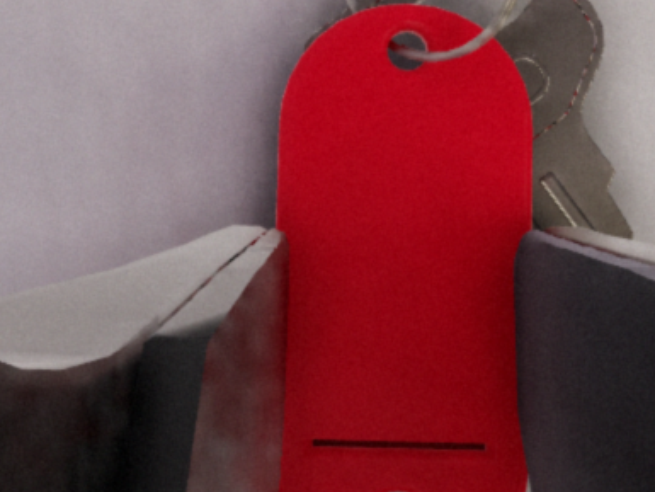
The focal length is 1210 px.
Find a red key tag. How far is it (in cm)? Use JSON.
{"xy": [407, 154], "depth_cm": 10.2}
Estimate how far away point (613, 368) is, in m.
0.070
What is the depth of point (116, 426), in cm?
3.7
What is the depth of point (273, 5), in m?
0.121
